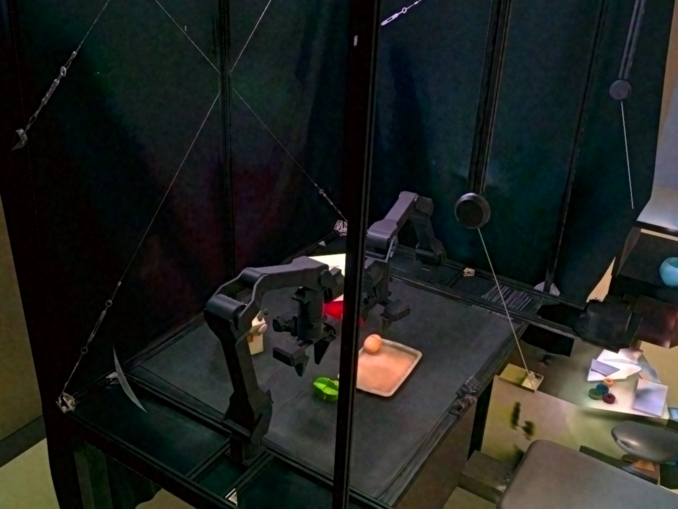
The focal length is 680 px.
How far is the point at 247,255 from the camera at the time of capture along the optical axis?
2.018m

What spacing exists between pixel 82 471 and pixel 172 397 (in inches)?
11.70

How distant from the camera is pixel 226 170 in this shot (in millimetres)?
1810

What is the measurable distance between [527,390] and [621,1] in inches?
43.39

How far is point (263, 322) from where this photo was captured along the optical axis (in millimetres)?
1719

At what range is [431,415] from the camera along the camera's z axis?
158.7 centimetres

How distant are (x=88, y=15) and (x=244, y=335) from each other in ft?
2.296

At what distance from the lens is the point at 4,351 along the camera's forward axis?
2.286 metres

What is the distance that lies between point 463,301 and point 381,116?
650 millimetres

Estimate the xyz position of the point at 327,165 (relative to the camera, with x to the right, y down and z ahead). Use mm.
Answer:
(-40, -295, 2263)

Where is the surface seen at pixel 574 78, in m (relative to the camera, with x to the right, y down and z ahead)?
(0.642, -0.479, 1.855)

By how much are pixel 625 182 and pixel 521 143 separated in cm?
31.4

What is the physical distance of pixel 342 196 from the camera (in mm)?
2385

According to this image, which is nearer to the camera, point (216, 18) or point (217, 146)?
point (216, 18)

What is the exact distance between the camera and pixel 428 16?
200.2 cm

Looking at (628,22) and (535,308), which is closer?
(628,22)

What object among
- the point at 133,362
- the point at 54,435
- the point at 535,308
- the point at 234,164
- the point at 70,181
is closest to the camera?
the point at 70,181

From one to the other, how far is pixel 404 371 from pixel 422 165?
0.771m

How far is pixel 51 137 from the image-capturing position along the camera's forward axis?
52.79 inches

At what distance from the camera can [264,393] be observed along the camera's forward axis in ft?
4.514

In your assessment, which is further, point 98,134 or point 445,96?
point 445,96

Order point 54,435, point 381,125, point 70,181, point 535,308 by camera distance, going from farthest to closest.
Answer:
1. point 381,125
2. point 535,308
3. point 54,435
4. point 70,181

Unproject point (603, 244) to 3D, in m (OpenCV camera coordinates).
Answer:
(0.790, -0.031, 2.033)
